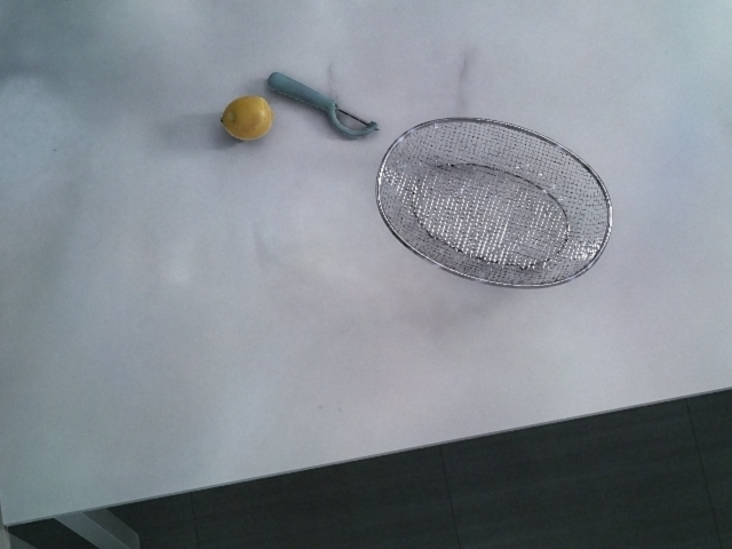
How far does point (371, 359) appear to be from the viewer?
2.208 m

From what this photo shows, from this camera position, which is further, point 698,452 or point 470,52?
point 698,452

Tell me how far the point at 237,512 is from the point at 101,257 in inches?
31.24

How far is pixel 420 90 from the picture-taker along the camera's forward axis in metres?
2.307

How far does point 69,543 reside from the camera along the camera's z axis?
290.3cm

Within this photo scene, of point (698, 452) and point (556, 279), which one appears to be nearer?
point (556, 279)

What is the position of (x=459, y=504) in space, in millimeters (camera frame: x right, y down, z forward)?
(159, 392, 2904)

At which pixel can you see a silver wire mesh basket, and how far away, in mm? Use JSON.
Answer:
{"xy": [581, 161], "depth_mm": 2201}

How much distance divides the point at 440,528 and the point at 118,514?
0.550 metres

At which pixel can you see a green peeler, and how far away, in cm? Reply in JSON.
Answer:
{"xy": [327, 103], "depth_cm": 228.5}

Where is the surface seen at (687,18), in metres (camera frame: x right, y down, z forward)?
(0.440, -0.349, 2.326)

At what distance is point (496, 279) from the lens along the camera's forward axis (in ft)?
7.211

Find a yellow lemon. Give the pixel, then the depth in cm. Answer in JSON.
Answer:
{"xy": [244, 120], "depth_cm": 224.4}

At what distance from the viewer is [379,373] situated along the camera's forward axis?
2.203m

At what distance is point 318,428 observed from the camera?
2.185 m

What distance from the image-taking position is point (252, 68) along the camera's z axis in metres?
2.322

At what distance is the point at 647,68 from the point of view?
2.308m

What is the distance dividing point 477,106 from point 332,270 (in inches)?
11.79

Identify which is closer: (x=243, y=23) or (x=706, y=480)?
(x=243, y=23)

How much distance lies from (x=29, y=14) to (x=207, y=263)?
1.440 feet
